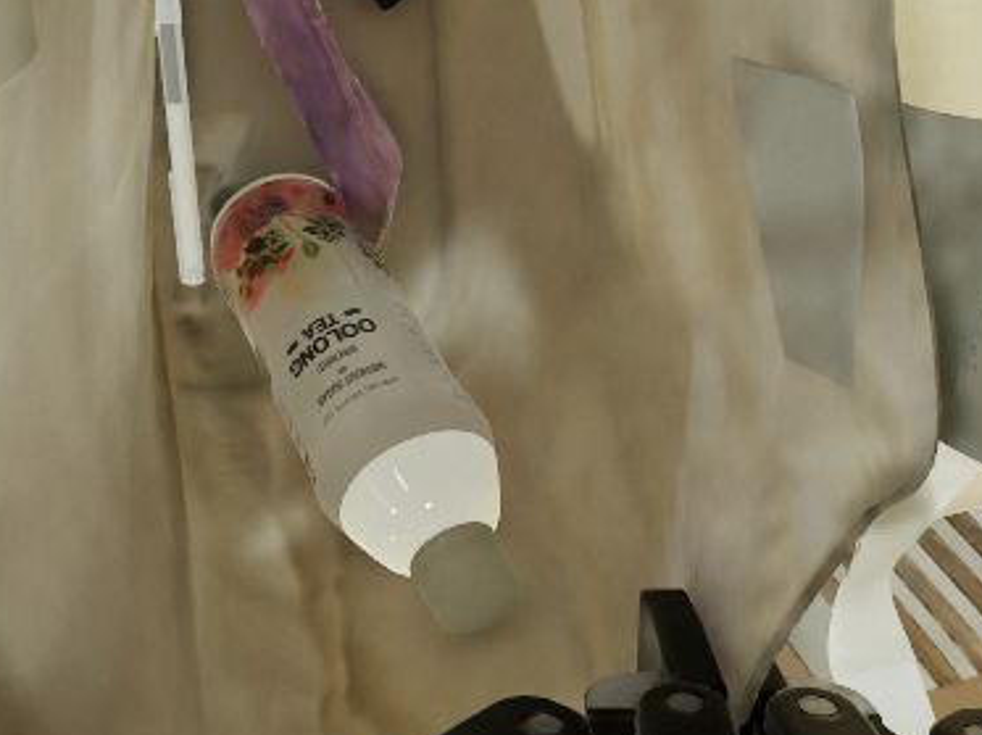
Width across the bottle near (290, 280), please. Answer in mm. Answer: about 61 mm
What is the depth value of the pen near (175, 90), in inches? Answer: about 15.2 in
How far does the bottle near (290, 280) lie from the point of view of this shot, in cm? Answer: about 36.9 cm
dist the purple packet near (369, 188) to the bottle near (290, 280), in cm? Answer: about 5.2 cm
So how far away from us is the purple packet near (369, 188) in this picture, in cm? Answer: about 38.7 cm
